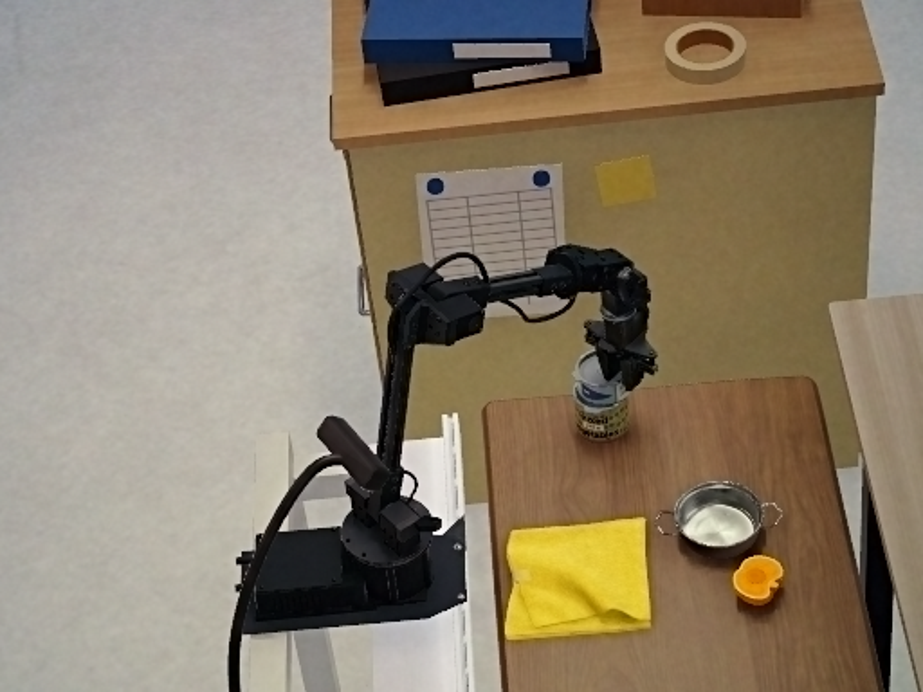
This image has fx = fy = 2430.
What's the minimum gripper opening that fits around the silver metal pot?
a: 10 cm
b: 15 cm
Answer: a
What's the minimum gripper opening that fits around the yellow cloth?
a: 7 cm
b: 15 cm
c: 5 cm
d: 10 cm
Answer: b
Find the distance between the yellow cloth and the camera.
a: 167 cm
b: 262 cm
Answer: b
Please report the distance between the lens and the silver metal pot.
a: 184 cm
b: 269 cm
Answer: b
Could you work out the distance between the orange toy pumpkin seen at (758, 584) and the silver metal pot seen at (716, 527)?
a: 21 cm
b: 12 cm
Answer: b
